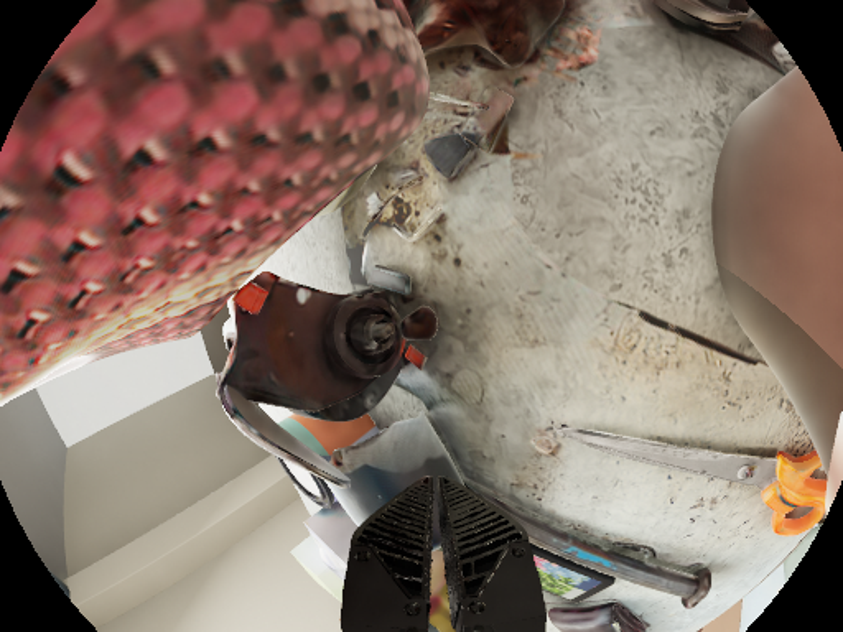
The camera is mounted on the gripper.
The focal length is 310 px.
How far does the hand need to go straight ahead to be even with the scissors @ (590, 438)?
About 24 millimetres, forward only.
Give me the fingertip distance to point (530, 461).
94 millimetres from the fingertips.
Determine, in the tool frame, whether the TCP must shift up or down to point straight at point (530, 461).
It's down in the gripper's frame.
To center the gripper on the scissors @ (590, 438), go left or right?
Right, as far as I can tell.
